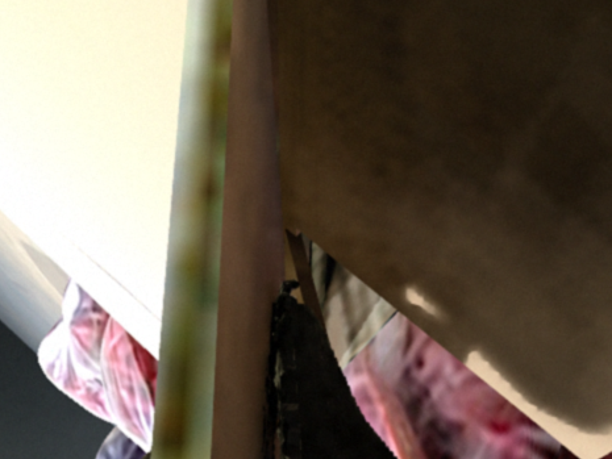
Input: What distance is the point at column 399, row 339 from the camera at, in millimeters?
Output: That's 562mm.
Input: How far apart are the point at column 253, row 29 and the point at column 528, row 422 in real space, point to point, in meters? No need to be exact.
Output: I get 0.48m.
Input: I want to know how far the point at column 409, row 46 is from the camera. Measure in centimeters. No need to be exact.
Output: I'd say 10cm.
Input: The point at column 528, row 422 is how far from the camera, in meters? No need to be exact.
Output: 0.51m, roughly.
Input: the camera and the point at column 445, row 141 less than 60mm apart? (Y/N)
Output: N.
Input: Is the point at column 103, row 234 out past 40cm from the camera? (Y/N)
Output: N.
